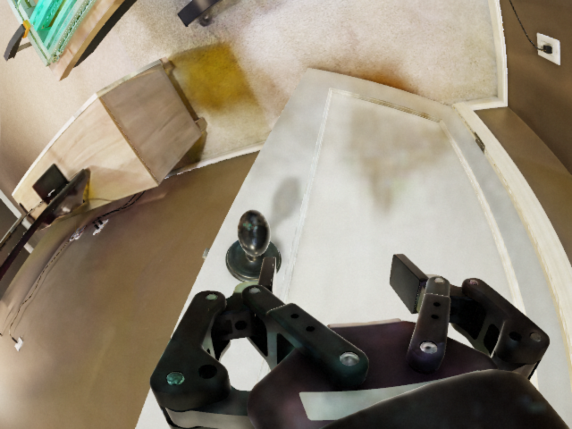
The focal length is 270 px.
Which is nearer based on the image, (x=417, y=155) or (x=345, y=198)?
(x=345, y=198)

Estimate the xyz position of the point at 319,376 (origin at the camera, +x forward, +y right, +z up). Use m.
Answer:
(0.069, 0.010, -0.047)

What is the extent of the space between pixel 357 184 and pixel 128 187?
35.73 inches

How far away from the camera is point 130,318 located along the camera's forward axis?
2.324 feet

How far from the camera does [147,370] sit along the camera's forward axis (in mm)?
544

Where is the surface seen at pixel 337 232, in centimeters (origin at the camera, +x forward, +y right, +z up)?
(39.4, 7.5, -2.7)

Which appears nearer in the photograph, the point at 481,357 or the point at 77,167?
the point at 481,357

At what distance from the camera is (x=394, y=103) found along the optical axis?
2.591 ft

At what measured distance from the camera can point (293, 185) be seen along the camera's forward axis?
1.432ft

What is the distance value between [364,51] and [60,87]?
1.766m

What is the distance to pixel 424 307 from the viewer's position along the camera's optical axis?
3.48 inches

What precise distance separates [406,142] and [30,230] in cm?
125.0

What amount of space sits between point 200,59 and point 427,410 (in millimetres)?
1254

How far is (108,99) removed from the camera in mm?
728

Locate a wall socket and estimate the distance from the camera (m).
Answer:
(541,44), 0.402 m

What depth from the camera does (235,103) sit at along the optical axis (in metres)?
1.125

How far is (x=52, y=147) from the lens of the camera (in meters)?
0.899

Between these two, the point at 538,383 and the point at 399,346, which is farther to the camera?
the point at 538,383
